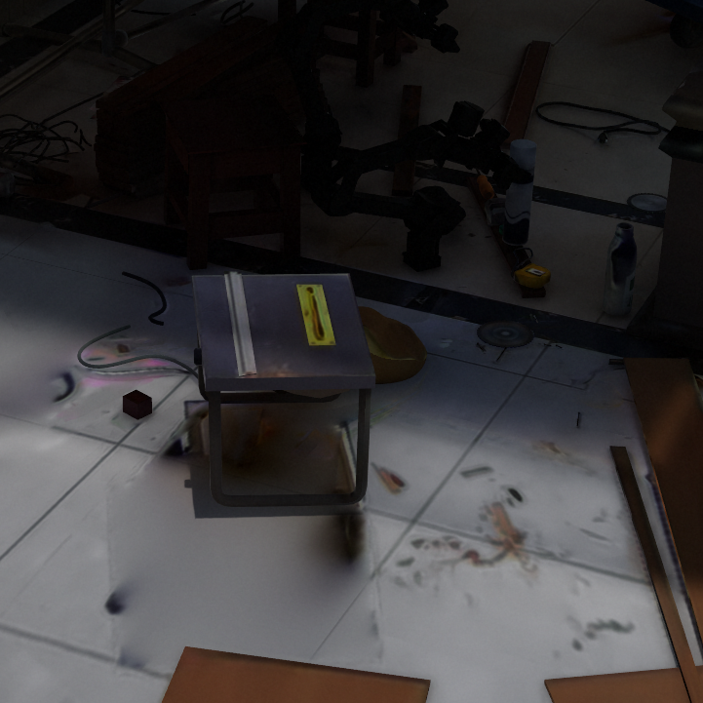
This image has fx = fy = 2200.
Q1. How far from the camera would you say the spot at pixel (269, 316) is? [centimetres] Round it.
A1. 404 centimeters

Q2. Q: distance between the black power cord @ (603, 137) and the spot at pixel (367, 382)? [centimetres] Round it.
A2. 182 centimeters

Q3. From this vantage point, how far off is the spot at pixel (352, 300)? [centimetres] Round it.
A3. 411 centimeters

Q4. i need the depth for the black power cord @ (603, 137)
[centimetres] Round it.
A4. 549 centimeters

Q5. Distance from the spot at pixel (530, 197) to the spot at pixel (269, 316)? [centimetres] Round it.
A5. 102 centimeters

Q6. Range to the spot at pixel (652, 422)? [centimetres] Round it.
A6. 424 centimeters

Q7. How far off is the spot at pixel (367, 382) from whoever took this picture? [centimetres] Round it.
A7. 387 centimeters

